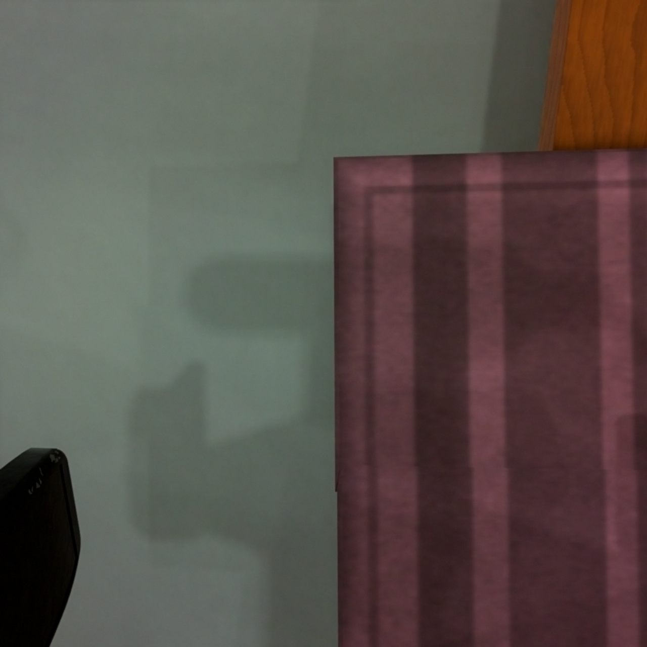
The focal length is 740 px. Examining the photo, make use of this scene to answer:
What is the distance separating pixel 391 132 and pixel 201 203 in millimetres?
73

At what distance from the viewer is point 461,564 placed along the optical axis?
0.156 m

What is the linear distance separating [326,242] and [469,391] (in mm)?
123

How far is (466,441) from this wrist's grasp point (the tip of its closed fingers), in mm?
38

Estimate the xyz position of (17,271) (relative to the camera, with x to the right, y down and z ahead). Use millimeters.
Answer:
(-114, -20, 277)

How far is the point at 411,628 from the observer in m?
0.156

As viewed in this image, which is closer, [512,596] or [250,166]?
[512,596]

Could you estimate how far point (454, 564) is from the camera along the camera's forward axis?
0.511ft

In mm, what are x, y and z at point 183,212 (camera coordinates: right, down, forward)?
(-51, -41, 272)

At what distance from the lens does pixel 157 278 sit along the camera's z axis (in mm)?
273

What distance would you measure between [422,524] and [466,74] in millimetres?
173

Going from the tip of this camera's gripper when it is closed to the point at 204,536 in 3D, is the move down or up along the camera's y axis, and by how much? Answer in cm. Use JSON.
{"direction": "down", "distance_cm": 4.9}

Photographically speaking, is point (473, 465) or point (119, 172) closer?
point (473, 465)

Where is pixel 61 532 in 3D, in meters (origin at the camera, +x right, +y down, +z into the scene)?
(-0.042, 0.033, 0.118)

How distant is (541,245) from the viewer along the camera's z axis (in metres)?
0.156

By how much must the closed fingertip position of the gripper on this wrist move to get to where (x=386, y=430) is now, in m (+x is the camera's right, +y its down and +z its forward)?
(0.004, -0.005, 0.033)

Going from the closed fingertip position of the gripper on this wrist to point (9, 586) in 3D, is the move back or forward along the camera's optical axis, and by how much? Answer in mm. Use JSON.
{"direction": "back", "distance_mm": 24}

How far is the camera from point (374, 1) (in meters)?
0.268

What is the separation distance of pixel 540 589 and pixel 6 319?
8.35 inches

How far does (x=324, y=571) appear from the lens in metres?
0.265

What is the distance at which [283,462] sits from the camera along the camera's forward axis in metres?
0.267

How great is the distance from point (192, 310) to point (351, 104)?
0.094 meters

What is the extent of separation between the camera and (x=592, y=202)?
0.156 meters

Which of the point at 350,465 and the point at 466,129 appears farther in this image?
the point at 466,129
